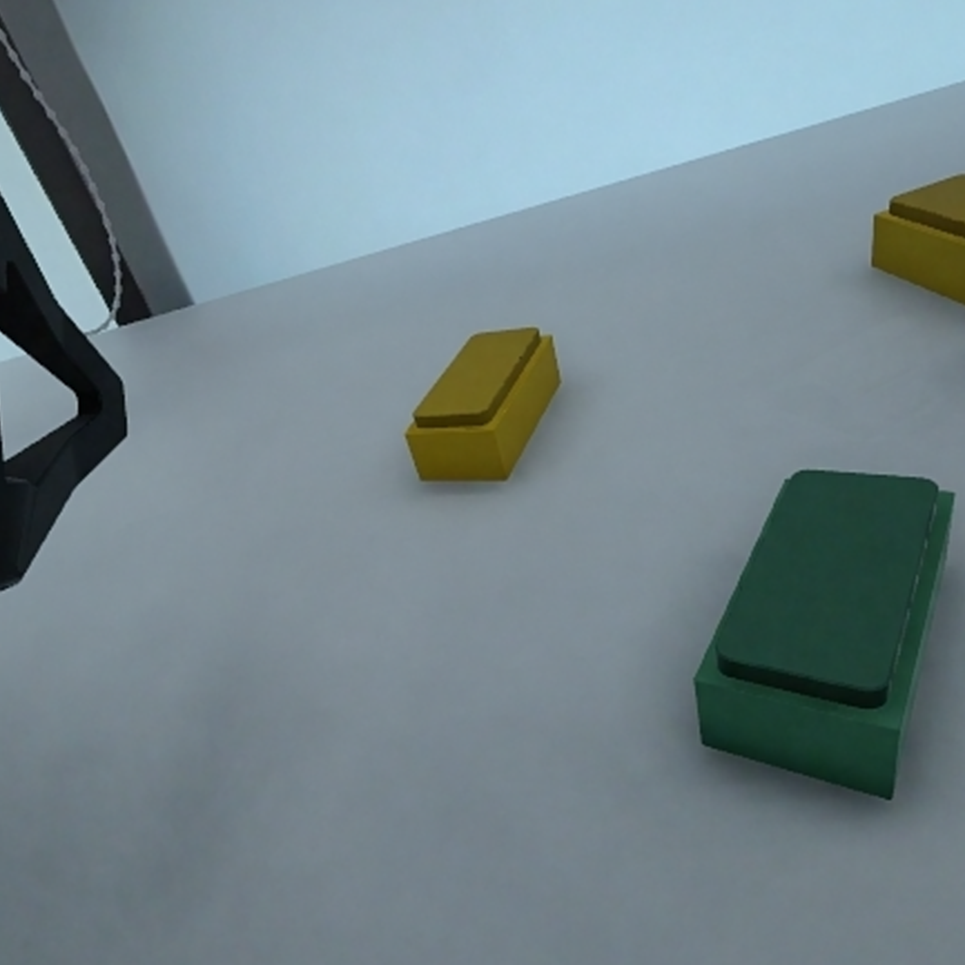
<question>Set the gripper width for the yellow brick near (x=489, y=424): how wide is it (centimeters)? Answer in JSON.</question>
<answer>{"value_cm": 3.7}</answer>
